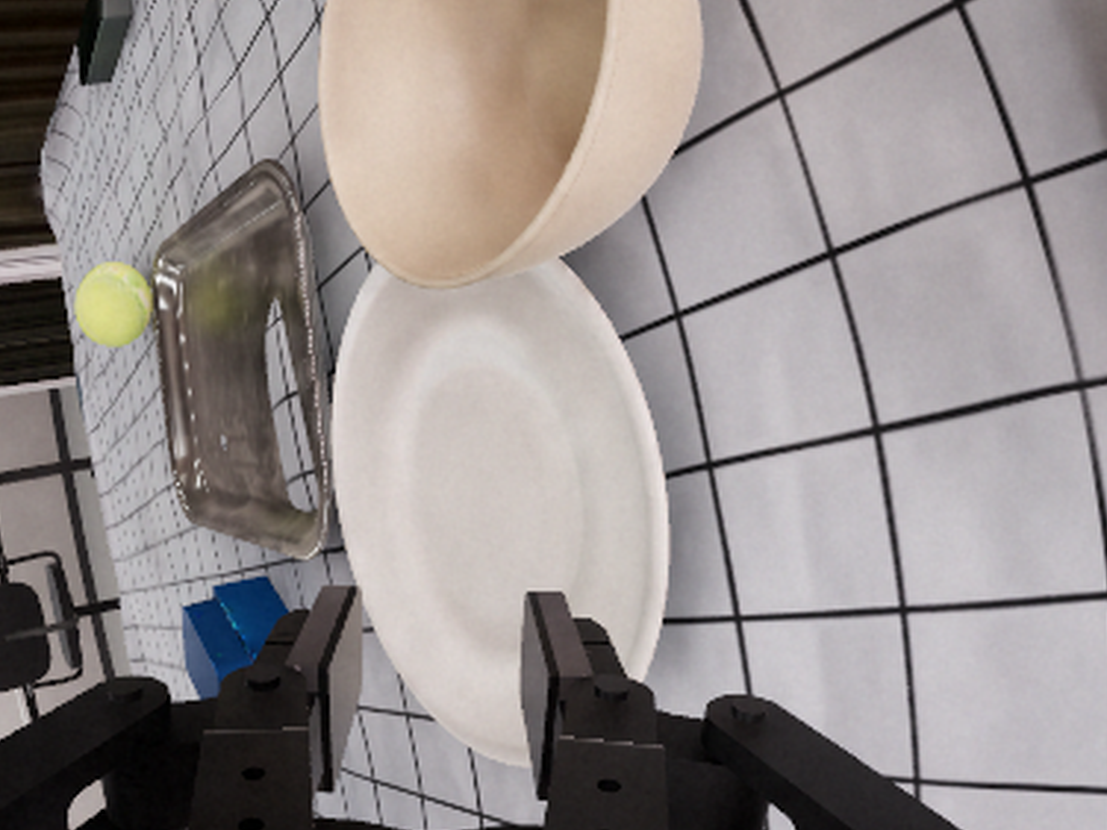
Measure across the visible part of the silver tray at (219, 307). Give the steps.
Physical span ≈ 18.7 cm
Edge pixels: (222, 191), (260, 546)
Apparent span = √((260 - 222)² + (546 - 191)²) = 357 px
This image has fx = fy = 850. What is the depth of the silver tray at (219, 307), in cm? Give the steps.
Distance from the camera = focal length × physical span / apparent span = 850 × 18.7 / 357 = 44.5 cm
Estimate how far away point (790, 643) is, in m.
0.189
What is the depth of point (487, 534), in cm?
28.5
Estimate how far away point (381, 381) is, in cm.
31.4
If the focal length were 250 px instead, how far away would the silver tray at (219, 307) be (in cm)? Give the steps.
Distance from the camera = focal length × physical span / apparent span = 250 × 18.7 / 357 = 13.1 cm
